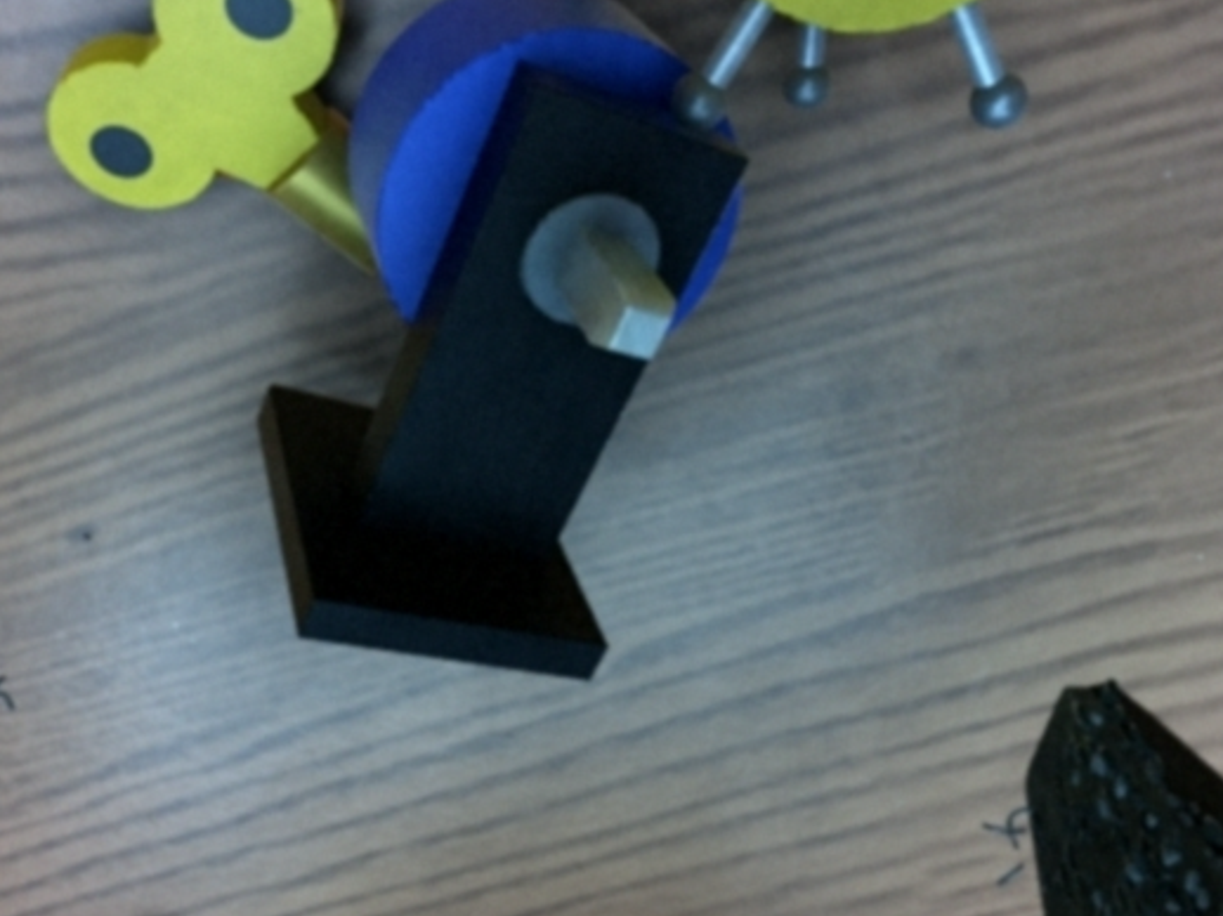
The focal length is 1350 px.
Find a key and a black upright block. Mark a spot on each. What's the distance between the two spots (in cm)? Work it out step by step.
Key: at (234, 31), depth: about 17.9 cm
Black upright block: at (489, 419), depth: about 18.0 cm
Gap in the image plane: about 6.1 cm
Depth gap = 18.0 - 17.9 = 0.1 cm
Total distance = sqrt(gap in the image plane^2 + depth gap^2) = sqrt(6.1^2 + 0.1^2) = 6.1 cm
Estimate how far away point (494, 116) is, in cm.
16.6
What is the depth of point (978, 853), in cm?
29.0
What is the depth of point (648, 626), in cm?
25.8
